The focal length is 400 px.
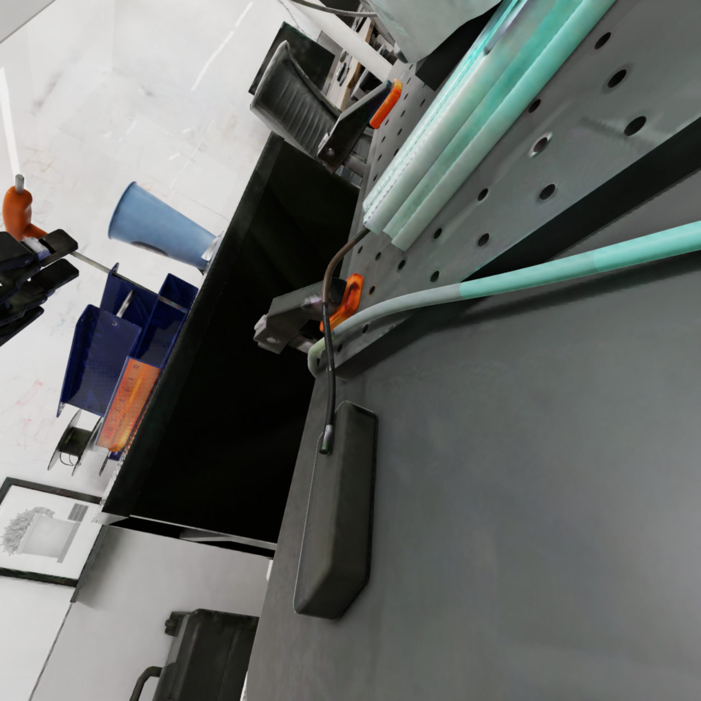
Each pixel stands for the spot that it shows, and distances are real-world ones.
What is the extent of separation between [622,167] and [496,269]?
0.044 m

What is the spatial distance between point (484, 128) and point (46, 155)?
220.7 centimetres

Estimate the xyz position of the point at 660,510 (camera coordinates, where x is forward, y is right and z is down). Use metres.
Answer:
(0.077, 0.059, 0.031)

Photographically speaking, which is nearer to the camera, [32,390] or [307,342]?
[307,342]

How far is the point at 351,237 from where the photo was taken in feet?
1.103

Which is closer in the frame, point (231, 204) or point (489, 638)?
point (489, 638)

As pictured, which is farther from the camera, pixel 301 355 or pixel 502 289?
pixel 301 355

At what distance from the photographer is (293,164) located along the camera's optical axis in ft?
1.809

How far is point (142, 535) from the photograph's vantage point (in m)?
1.428

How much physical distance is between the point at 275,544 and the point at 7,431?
1.441 metres

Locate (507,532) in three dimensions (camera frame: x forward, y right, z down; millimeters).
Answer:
(103, 40, 46)

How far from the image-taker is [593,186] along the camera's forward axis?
0.356 feet

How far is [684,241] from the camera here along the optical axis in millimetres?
85

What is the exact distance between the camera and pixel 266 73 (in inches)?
56.17

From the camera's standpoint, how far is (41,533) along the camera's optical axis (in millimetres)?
1271

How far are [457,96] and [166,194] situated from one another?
84.68 inches

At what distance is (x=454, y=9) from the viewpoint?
0.160 metres
